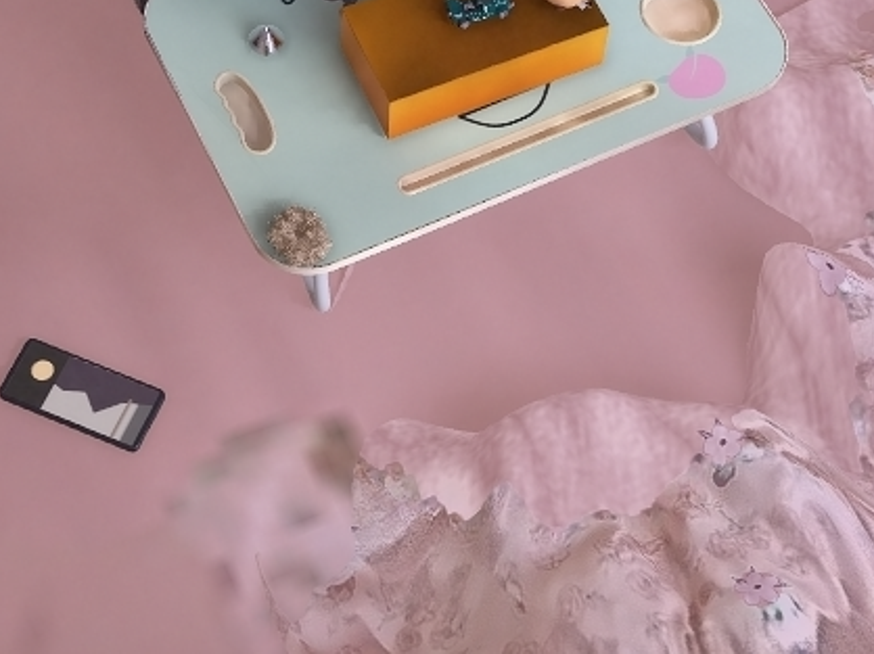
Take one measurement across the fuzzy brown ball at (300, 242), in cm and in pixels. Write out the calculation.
True span ~ 6.4 cm
Edge pixels: (285, 211), (313, 267)
Span in the image = sqrt((313 - 285)**2 + (267 - 211)**2) = 63 px
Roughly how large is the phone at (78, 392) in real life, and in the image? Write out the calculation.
True span ~ 15.9 cm
Edge pixels: (12, 366), (152, 423)
Span in the image = sqrt((152 - 12)**2 + (423 - 366)**2) = 151 px
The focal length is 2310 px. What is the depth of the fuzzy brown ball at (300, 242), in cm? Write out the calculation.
Distance = focal length * true span / span in the image = 2310 * 6.4 / 63 = 234.7 cm
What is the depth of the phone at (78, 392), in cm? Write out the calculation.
Distance = focal length * true span / span in the image = 2310 * 15.9 / 151 = 243.2 cm
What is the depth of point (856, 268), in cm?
242.7
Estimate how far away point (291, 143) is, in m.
2.37
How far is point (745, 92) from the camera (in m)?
2.41
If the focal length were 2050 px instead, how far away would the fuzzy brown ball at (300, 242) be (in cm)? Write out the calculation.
Distance = focal length * true span / span in the image = 2050 * 6.4 / 63 = 208.3 cm
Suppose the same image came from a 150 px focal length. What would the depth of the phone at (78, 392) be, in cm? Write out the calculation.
Distance = focal length * true span / span in the image = 150 * 15.9 / 151 = 15.8 cm
